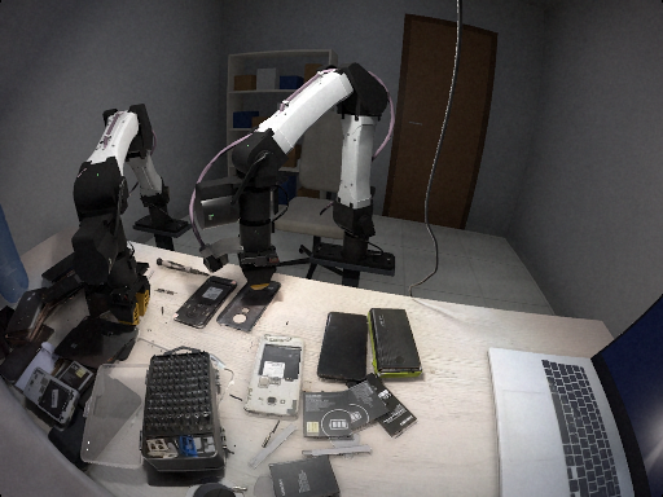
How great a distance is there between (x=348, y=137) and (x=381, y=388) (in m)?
0.46

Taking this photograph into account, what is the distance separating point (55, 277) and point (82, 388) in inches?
14.86

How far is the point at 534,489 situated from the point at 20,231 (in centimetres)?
225.4

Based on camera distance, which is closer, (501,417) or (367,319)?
(501,417)

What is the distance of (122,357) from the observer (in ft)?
1.15

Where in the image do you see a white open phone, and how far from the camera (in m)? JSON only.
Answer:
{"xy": [282, 392], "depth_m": 0.353}

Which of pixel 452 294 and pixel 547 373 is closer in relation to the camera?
pixel 547 373

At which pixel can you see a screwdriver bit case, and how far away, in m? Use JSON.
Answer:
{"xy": [178, 394], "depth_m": 0.291}

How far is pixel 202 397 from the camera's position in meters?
0.29

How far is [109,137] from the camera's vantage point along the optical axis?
34.6cm

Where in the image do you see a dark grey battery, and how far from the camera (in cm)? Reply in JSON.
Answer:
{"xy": [330, 408], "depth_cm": 33.8}

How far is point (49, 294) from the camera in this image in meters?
0.39

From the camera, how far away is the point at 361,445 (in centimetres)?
29.0

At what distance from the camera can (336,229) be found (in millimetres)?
1533

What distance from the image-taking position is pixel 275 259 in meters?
0.48

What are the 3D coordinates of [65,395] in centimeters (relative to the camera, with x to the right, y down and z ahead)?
(-39.1, 21.6, 24.6)

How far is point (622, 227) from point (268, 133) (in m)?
1.93

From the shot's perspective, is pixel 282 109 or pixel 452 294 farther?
pixel 452 294

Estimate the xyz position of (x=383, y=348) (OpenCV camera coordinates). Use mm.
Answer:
(81, 156, 418)

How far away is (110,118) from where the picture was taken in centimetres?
39.1
